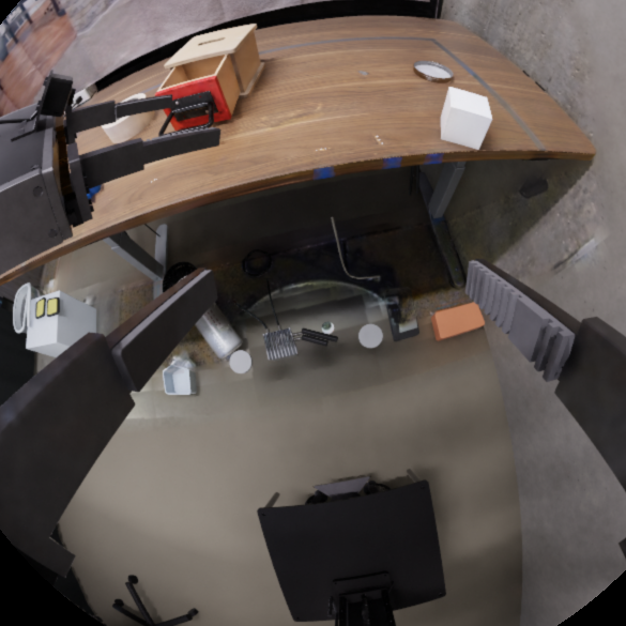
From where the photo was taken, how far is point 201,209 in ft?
4.656

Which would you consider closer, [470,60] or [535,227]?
[470,60]

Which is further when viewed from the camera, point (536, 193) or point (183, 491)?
point (183, 491)

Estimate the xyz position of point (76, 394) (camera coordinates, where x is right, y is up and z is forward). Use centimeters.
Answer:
(-4.5, -1.7, 4.0)

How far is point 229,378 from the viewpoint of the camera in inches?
45.62

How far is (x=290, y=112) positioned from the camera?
1.283 ft

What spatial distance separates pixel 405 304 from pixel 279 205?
782mm

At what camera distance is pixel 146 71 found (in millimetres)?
553

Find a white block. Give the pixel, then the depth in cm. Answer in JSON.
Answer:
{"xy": [460, 108], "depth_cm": 28.3}

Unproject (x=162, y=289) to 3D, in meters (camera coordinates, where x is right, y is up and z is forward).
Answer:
(-0.740, 0.097, 1.271)

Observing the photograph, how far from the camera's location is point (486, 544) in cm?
82.5

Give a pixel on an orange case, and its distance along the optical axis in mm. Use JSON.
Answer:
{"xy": [448, 319], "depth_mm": 1071}

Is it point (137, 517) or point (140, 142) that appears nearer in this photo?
point (140, 142)

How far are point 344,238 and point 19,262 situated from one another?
1270 millimetres

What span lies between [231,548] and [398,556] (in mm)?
751

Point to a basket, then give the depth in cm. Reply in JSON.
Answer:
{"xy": [17, 316], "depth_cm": 104.6}

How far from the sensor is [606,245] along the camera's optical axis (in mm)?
394

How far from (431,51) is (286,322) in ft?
3.565

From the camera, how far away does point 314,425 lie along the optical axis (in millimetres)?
1076

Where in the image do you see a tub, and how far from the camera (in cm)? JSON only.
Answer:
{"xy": [174, 373], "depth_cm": 118.0}

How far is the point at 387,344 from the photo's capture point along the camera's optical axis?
1.134m

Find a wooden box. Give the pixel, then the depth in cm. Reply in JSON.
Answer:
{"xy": [250, 72], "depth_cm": 41.2}
